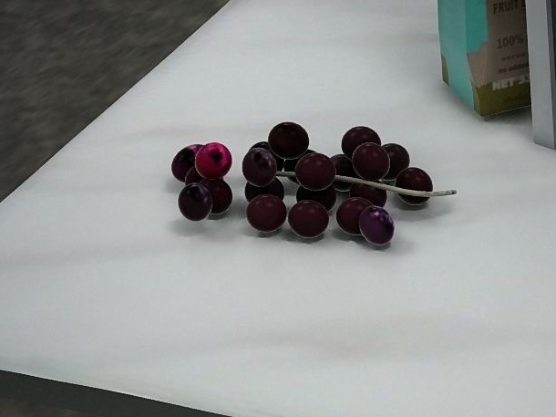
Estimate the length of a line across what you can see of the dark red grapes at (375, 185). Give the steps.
Actual size ≈ 10.7 cm
Opposite edges: (242, 172), (455, 194)
Apparent size = sqrt((455 - 242)^2 + (194 - 172)^2) = 214 px
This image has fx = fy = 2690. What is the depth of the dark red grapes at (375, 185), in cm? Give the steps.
Depth = focal length * actual size / apparent size = 2690 * 10.7 / 214 = 134.5 cm
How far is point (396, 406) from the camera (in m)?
1.21
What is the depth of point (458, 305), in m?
1.28
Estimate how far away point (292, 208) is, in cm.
133.8
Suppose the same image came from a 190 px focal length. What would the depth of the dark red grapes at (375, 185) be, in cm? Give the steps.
Depth = focal length * actual size / apparent size = 190 * 10.7 / 214 = 9.5 cm
